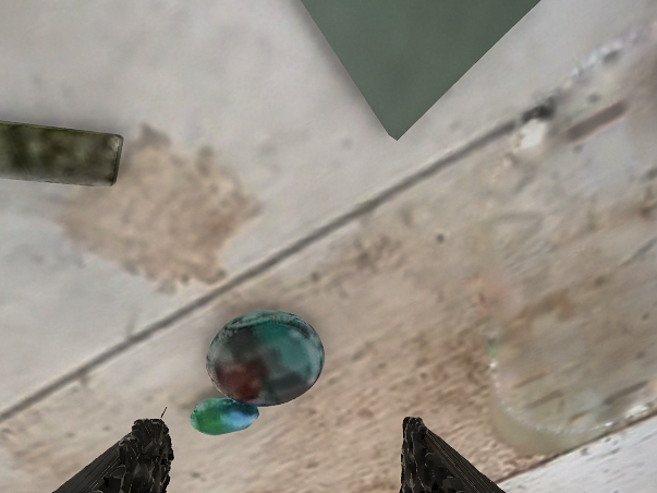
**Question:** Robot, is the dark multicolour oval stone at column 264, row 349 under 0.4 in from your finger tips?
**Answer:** No.

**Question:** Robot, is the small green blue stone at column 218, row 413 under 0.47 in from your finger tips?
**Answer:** No.

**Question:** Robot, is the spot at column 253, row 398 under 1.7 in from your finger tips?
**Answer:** Yes.

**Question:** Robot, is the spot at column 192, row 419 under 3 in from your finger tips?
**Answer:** Yes.

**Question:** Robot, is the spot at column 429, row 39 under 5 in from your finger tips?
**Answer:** Yes.

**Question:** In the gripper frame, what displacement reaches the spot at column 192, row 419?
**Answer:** Left 1.0 in, down 0.5 in, forward 0.8 in.

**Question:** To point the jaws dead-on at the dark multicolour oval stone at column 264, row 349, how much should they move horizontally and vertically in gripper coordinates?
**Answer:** Left 0.2 in, up 0.5 in.

